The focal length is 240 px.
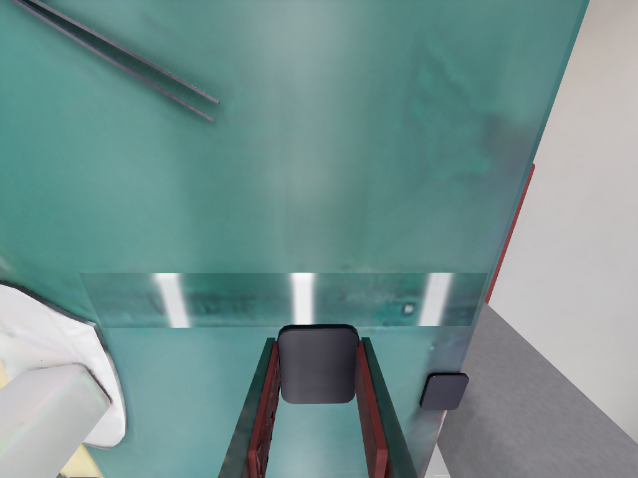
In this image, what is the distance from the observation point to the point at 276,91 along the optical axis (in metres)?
0.120

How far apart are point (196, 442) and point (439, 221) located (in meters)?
0.300

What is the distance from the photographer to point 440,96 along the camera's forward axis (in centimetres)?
12.2

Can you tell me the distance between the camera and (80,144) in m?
0.127

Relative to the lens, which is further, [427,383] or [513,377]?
[513,377]

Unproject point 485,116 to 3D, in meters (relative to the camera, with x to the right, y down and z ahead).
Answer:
(0.089, -0.066, 0.126)

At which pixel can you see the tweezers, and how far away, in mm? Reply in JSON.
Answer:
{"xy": [131, 71], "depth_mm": 108}

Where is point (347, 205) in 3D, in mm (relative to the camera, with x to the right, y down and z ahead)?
(17, -21, 143)

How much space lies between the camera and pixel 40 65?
114 mm

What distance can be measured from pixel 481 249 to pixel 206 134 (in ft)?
0.600

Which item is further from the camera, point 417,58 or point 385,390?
point 417,58

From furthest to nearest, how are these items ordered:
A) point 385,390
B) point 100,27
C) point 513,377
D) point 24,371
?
1. point 513,377
2. point 24,371
3. point 100,27
4. point 385,390

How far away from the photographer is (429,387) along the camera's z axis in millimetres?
201

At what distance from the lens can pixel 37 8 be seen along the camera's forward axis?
10.6cm

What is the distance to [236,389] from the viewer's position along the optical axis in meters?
0.203

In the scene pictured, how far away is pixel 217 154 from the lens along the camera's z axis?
13.1 cm

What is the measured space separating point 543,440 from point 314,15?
0.381 metres

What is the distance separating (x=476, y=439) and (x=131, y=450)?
1.159ft
